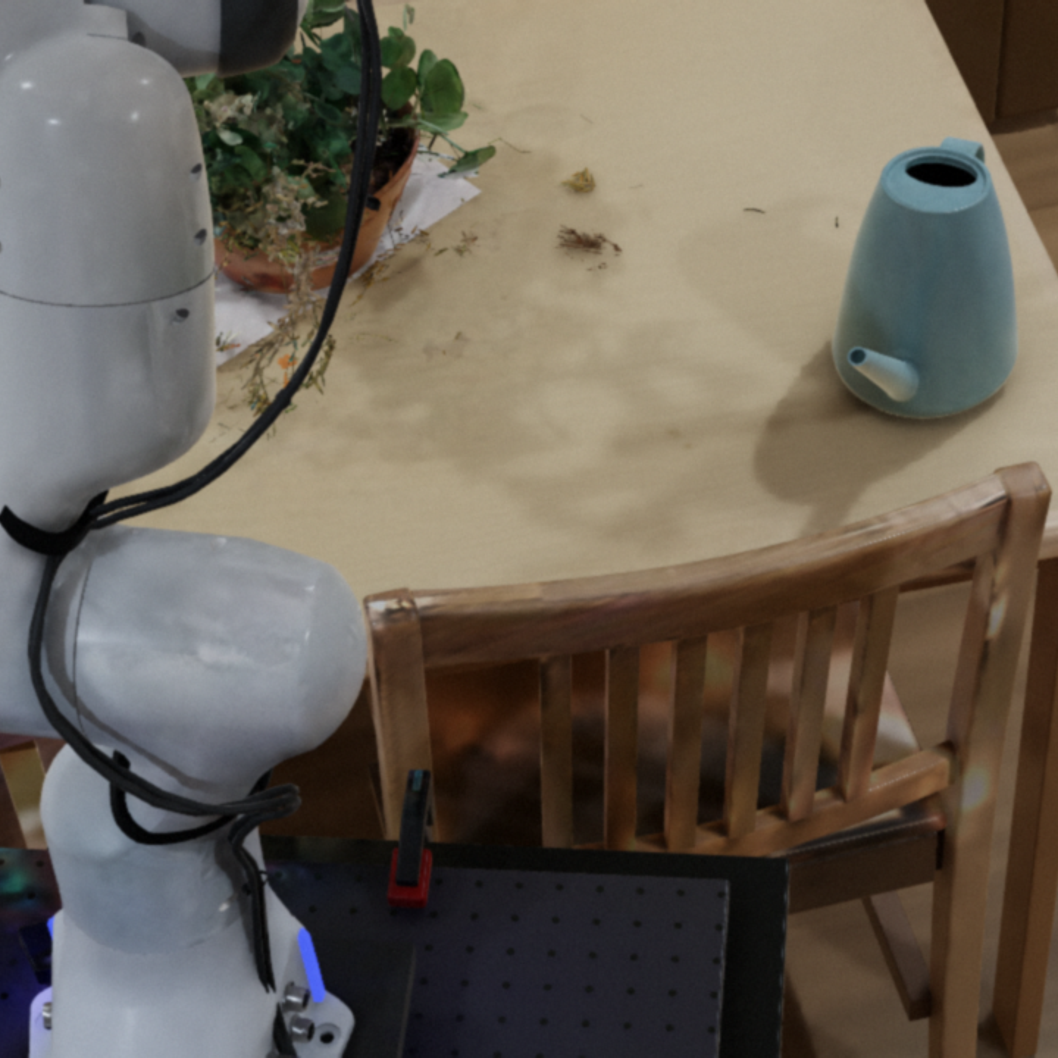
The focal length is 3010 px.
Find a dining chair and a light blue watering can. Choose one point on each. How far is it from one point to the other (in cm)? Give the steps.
Dining chair: pixel (781, 757), depth ≈ 237.1 cm
Light blue watering can: pixel (936, 269), depth ≈ 212.5 cm
Difference across the image ≈ 37.8 cm
Depth difference = 237.1 − 212.5 = 24.6 cm
Total distance = √(difference across the image² + depth difference²) = √(37.8² + 24.6²) = 45.1 cm
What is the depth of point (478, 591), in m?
1.95
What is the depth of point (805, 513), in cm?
214.6
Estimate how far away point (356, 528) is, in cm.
214.0
